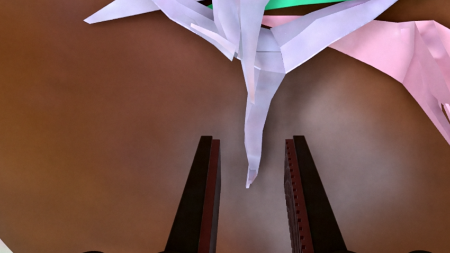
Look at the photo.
Query: Gripper pointing at the lavender crane @ 306,29 with under 0.02 metres of offset from its axis? (Y/N)
Result: N.
Query: Tell me the end-effector-frame translation to the point at 369,119. I need it in m.
Result: Right 0.051 metres, up 0.008 metres and forward 0.024 metres.
